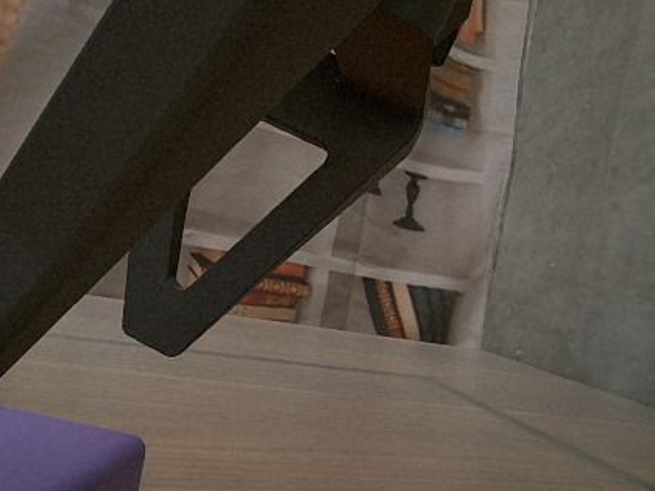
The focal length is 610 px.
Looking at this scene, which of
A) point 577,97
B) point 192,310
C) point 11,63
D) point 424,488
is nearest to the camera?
point 192,310

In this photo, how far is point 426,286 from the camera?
0.808m

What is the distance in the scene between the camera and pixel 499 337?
2.645ft

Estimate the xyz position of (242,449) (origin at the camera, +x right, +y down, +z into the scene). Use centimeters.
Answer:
(-3.4, 8.2, 24.4)

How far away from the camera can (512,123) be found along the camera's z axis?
850 mm

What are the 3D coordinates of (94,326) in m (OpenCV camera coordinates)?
(-0.178, 0.062, 0.465)

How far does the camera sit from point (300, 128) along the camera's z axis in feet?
0.457

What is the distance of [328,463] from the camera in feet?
0.805

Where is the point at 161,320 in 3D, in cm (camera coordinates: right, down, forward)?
(-3.8, 1.7, 13.9)

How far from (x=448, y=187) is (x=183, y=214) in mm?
721

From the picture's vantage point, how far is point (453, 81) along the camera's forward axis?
2.763 feet

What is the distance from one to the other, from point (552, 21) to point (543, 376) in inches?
19.37

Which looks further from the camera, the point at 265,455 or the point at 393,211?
the point at 393,211

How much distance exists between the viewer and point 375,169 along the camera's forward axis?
137 millimetres

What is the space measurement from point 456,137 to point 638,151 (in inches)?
10.24

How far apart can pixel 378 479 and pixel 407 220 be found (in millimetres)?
602

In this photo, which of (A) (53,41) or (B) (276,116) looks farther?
(A) (53,41)

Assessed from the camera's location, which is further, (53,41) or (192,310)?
(53,41)

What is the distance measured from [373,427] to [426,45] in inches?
9.99

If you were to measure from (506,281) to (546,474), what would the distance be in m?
0.553

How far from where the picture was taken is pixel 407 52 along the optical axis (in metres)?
0.099

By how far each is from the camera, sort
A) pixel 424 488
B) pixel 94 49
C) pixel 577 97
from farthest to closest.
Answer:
pixel 577 97, pixel 424 488, pixel 94 49

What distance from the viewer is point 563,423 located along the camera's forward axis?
41.5 cm
